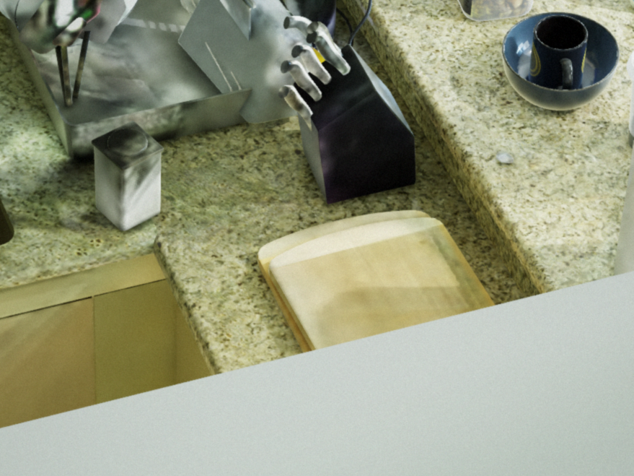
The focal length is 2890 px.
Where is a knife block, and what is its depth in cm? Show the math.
Location: (351, 103)
Edge pixels: (299, 123), (384, 85)
Size in the image = √((384 - 299)² + (123 - 85)²) = 93 px
Actual size ≈ 14.4 cm
Distance = focal length × actual size / size in the image = 2890 × 14.4 / 93 = 447.5 cm
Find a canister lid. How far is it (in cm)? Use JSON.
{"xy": [133, 144], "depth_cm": 435.2}
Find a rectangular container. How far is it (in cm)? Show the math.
Location: (134, 196)
Edge pixels: (95, 188), (160, 188)
Size in the image = 160 - 95 = 65 px
Actual size ≈ 10.1 cm
Distance = focal length × actual size / size in the image = 2890 × 10.1 / 65 = 449.1 cm
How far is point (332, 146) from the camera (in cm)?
437.9
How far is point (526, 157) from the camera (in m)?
4.392
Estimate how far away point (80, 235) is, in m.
4.411
